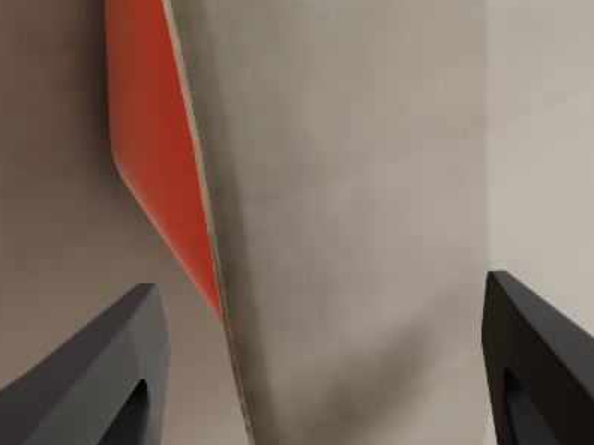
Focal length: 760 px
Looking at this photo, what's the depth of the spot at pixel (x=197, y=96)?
9.3 centimetres.
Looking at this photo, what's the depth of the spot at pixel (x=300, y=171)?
10.1 centimetres.
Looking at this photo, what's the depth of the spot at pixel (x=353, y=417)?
12.3 centimetres.
